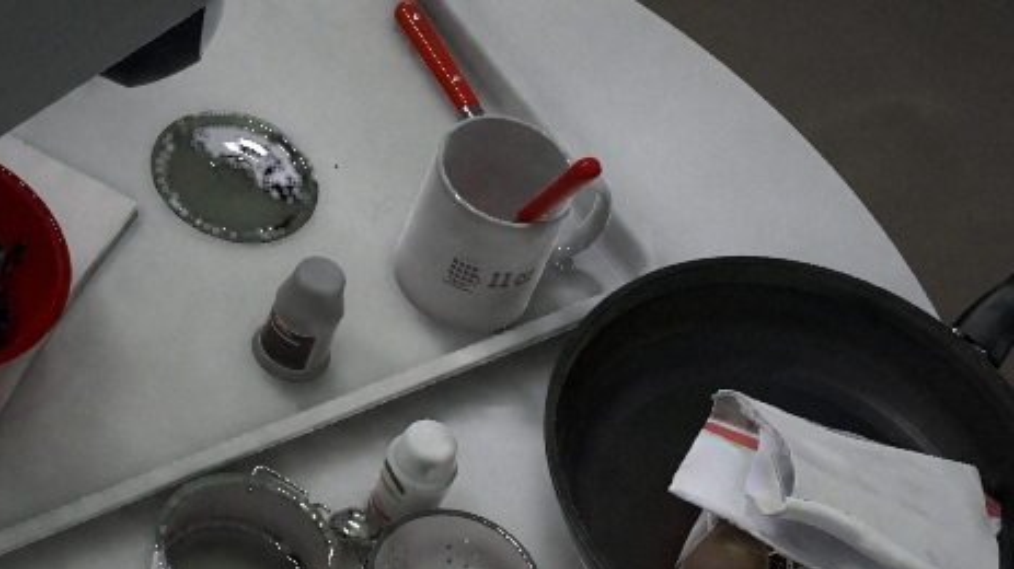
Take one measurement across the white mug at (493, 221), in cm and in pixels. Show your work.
Actual span: about 12.4 cm
Edge pixels: (421, 312), (556, 142)
Span in the image = sqrt((556 - 421)^2 + (312 - 142)^2) = 217 px
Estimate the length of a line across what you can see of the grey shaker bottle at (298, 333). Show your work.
Actual span: about 3.9 cm
Edge pixels: (265, 322), (330, 345)
Span in the image = sqrt((330 - 265)^2 + (345 - 322)^2) = 69 px
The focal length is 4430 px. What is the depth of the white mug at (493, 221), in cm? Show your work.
Distance = focal length * actual span / span in the image = 4430 * 12.4 / 217 = 253.1 cm
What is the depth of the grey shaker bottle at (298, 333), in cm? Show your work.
Distance = focal length * actual span / span in the image = 4430 * 3.9 / 69 = 250.4 cm
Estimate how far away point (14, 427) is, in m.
2.404
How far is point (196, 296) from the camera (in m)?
2.497
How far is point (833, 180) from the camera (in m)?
2.701
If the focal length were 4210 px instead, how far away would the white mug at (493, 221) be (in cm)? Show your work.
Distance = focal length * actual span / span in the image = 4210 * 12.4 / 217 = 240.6 cm
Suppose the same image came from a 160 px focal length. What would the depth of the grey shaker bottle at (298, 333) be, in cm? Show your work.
Distance = focal length * actual span / span in the image = 160 * 3.9 / 69 = 9.0 cm
